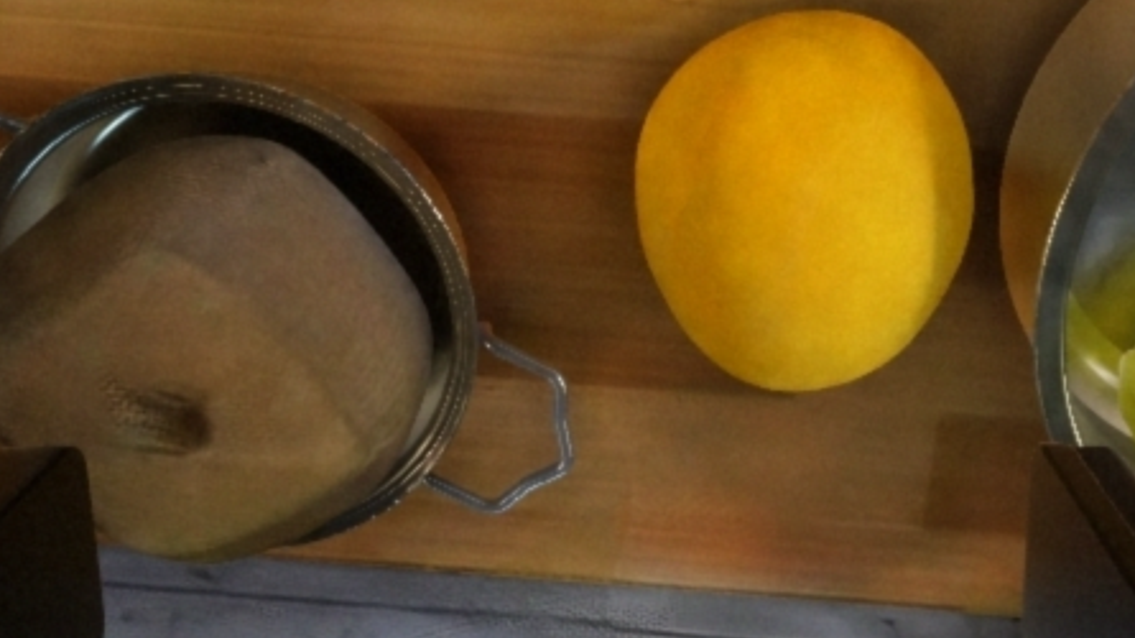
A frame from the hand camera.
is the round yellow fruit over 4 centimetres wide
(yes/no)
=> Yes
